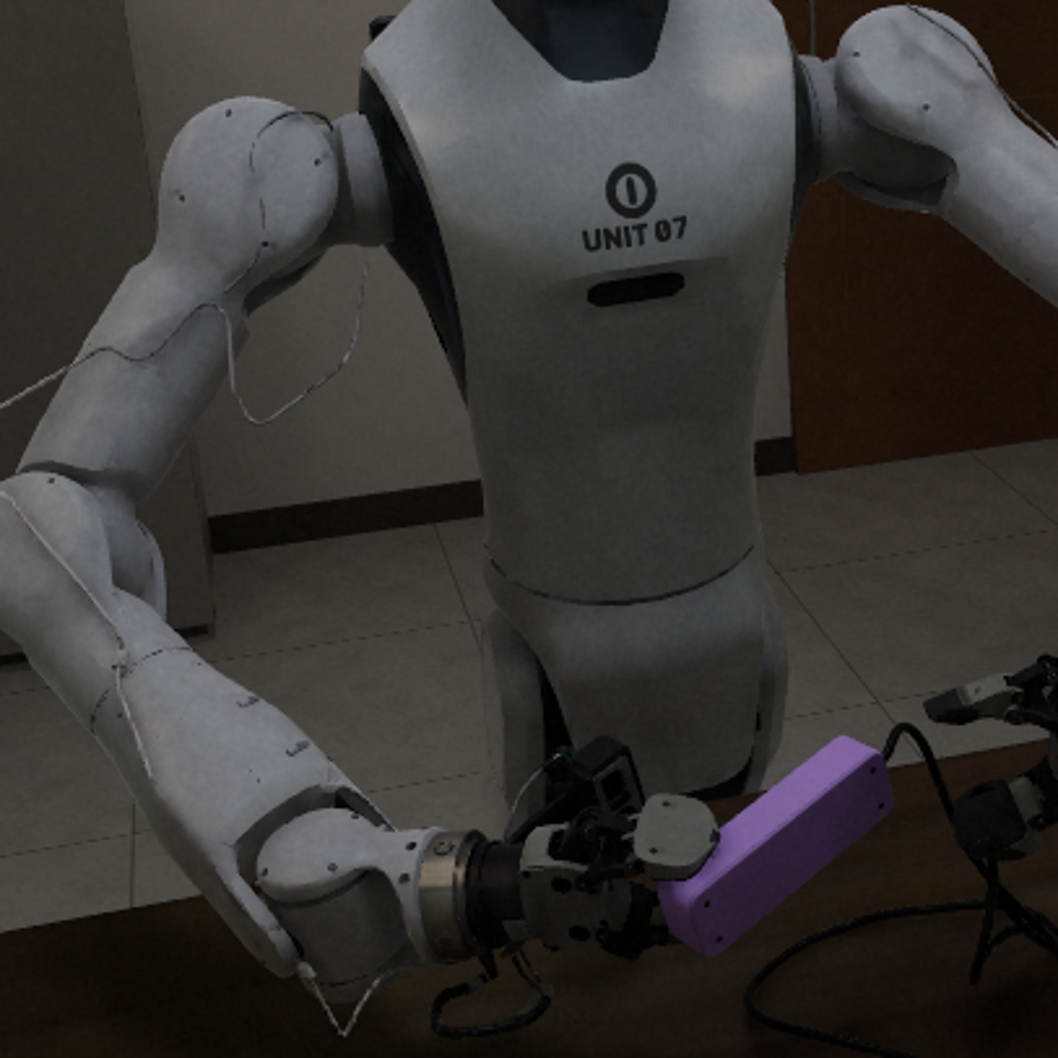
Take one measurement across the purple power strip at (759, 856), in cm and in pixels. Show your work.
True size ≈ 16.5 cm
Edges: (670, 931), (883, 755)
Size in the image = √((883 − 670)² + (931 − 755)²) = 276 px
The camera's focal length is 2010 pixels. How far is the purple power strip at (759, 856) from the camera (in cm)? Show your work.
Distance = focal length × true size / size in the image = 2010 × 16.5 / 276 = 120.2 cm
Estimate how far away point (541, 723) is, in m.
1.614
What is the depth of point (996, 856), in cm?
119.6
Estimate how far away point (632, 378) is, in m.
1.452
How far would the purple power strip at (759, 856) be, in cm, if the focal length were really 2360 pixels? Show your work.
Distance = focal length × true size / size in the image = 2360 × 16.5 / 276 = 141.1 cm
